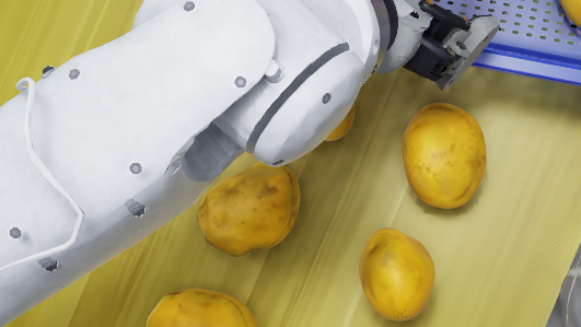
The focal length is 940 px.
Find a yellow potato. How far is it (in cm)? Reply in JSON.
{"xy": [432, 139], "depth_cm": 74.4}
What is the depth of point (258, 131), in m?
0.457
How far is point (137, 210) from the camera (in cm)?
43.4
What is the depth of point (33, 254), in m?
0.429
